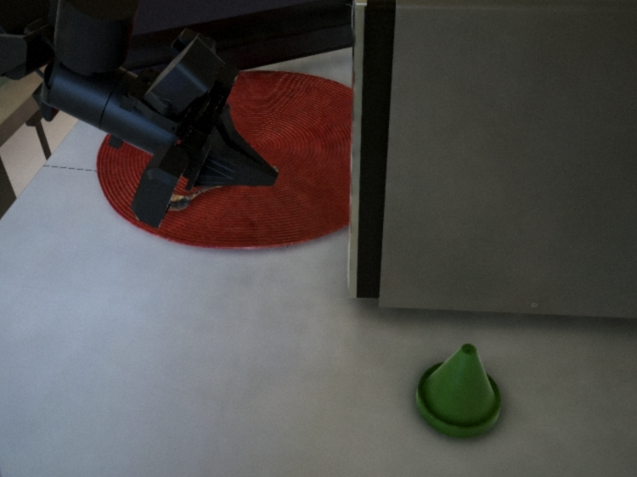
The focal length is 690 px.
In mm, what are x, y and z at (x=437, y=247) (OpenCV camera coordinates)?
(98, 7, 563)

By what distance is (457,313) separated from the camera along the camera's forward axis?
640mm

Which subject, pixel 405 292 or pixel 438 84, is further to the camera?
pixel 405 292

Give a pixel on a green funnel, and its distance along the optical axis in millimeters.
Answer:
(459, 391), 529 millimeters

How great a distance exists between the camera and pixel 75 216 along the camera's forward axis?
750 millimetres

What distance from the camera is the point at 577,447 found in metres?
0.536

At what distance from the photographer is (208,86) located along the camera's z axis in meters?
0.547

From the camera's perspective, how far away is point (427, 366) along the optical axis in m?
0.596

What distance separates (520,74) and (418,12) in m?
0.082

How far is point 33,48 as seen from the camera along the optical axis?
0.549m

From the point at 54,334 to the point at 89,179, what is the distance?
0.770ft

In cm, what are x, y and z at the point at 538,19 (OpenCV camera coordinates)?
(13.8, -13.7, 43.0)

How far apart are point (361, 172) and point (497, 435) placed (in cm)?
23.5

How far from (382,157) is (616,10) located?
0.180 metres

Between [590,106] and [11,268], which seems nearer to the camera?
[590,106]

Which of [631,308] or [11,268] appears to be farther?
[11,268]

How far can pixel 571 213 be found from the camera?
0.529 metres

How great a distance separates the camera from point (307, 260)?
69.5 centimetres
